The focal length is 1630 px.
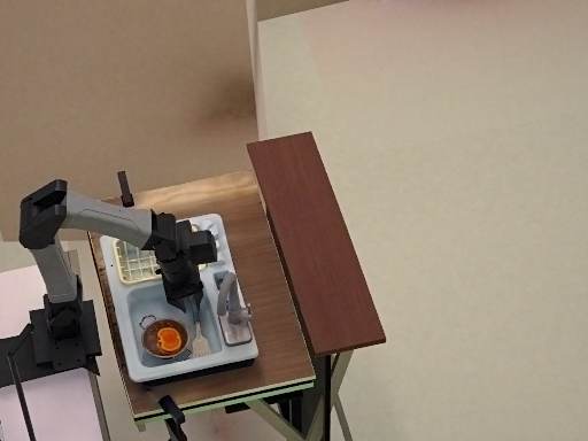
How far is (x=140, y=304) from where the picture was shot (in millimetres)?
3508

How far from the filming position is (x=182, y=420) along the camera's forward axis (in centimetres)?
333.6

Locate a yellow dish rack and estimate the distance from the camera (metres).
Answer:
(155,277), 3.480 metres

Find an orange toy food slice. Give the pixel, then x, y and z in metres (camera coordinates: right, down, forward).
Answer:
(169, 341), at (-0.260, 0.253, 3.407)

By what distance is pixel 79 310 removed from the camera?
3.404 meters

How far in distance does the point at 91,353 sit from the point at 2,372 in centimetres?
19.1

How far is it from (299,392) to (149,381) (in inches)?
22.32

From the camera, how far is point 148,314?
3503 mm

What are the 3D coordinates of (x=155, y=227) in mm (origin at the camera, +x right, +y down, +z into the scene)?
(-275, 15, 3247)

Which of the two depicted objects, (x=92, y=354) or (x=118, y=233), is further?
(x=92, y=354)

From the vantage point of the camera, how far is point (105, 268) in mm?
3515

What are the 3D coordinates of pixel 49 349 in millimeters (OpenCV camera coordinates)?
(-521, 276, 3485)

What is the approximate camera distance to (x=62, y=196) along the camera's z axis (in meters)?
3.189

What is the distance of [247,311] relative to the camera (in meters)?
3.377

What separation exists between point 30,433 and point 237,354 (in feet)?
1.474

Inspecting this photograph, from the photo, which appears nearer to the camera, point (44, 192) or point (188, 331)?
point (44, 192)

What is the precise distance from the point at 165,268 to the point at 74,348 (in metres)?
0.309

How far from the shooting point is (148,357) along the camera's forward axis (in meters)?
3.433
